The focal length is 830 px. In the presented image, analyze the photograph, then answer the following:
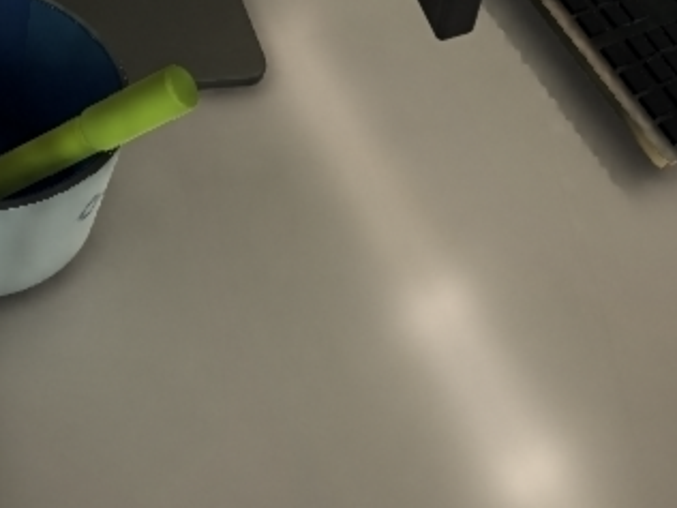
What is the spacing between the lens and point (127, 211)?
0.386 metres

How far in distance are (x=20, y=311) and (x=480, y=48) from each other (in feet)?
1.018

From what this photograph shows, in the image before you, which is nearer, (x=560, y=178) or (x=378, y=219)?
(x=378, y=219)

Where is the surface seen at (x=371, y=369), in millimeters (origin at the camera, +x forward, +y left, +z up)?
(384, -15, -52)

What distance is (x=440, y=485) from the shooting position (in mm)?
367

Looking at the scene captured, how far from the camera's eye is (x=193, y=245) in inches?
15.24

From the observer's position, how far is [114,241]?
0.377 meters

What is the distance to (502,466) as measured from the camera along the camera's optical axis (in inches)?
14.97

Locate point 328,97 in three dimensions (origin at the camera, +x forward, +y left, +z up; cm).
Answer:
(45.4, 0.5, 8.6)

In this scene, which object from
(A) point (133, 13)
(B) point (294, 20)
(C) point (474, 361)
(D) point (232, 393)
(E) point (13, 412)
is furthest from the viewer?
(B) point (294, 20)

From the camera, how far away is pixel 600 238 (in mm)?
463

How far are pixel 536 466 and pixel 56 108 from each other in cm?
26.5

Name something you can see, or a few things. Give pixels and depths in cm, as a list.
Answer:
- highlighter (65, 148): 28.1 cm

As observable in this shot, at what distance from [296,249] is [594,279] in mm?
165

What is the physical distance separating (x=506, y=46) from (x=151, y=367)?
303 millimetres

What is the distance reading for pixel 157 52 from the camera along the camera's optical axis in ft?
1.385

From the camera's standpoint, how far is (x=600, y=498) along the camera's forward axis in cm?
38.7
